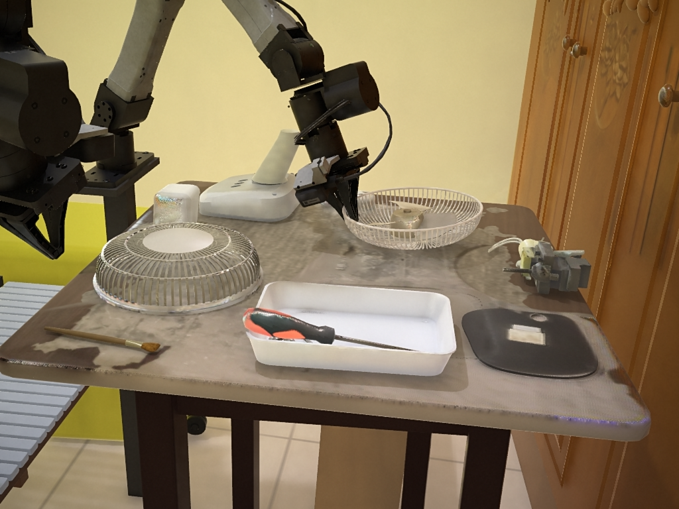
distance the grey fan motor seen at 530,262 and the black base plate seen at 569,356
I need it in meters. Use a full sentence. The distance separating the grey fan motor seen at 530,262 and the black base plate seen at 569,356 is roughly 0.197 m.
Is the grey fan motor seen at 530,262 further away from the camera than the black base plate seen at 569,356? Yes
Length of the straight line joining pixel 447,217 and pixel 9,136 (meters)? Use a full sentence. The direct distance between pixel 447,217 and pixel 9,136 works out to 0.669 m.
Give me the depth of pixel 9,136. I need it in meters. Tell me briefly. Measured from the camera, pixel 9,136 is 0.575 m away.
Estimate the distance from the camera to pixel 159,215. I need it in meters. Tell me briefly. Measured from the camera, pixel 159,215 is 1.083 m away.
